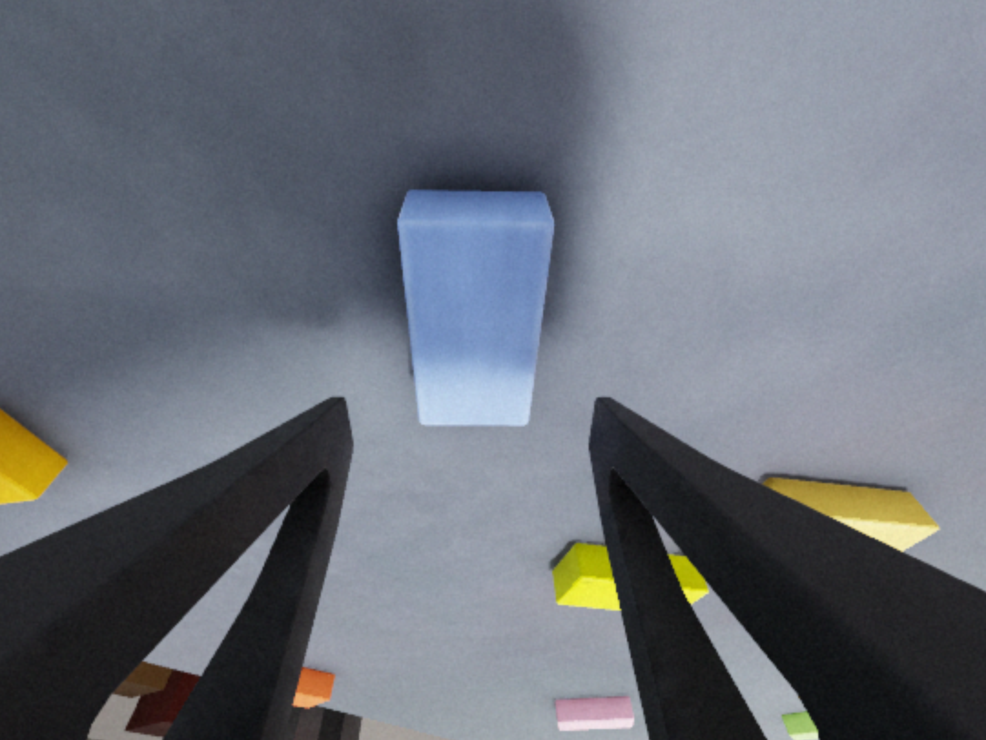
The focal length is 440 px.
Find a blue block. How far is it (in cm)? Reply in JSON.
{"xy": [458, 301], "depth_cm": 9.4}
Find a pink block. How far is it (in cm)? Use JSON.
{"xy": [602, 715], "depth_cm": 35.3}
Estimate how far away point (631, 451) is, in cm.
6.9
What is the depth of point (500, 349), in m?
0.103
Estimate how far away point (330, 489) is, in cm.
8.1
